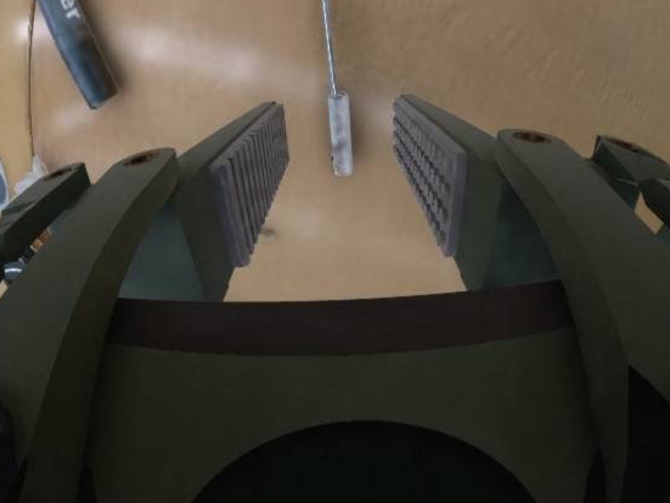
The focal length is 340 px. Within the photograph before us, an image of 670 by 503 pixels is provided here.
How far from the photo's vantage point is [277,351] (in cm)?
2.1

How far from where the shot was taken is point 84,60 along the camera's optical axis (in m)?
0.109

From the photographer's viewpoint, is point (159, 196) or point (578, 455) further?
point (159, 196)

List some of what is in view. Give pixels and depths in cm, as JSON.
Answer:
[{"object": "dark blue marker", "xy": [73, 29], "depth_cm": 9.9}, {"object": "spoon", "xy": [338, 128], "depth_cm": 13.9}]

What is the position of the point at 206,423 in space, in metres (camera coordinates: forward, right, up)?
(0.016, -0.007, -0.009)

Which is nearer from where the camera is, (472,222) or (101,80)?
(472,222)

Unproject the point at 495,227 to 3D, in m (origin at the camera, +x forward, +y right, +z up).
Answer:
(0.044, 0.023, 0.003)

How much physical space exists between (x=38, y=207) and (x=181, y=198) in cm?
2.2

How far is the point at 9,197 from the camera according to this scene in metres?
0.175

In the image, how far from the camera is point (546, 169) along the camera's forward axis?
3.0 centimetres

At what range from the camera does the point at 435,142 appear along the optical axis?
0.064 metres

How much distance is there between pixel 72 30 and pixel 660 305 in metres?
0.197

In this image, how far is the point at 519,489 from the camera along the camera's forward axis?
0.053 feet

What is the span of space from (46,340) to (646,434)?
0.033 m

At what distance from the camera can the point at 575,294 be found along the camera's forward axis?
0.019 m

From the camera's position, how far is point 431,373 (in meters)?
0.018

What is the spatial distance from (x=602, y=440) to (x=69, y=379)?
0.092ft

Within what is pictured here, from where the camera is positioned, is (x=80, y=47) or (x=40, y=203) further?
(x=80, y=47)
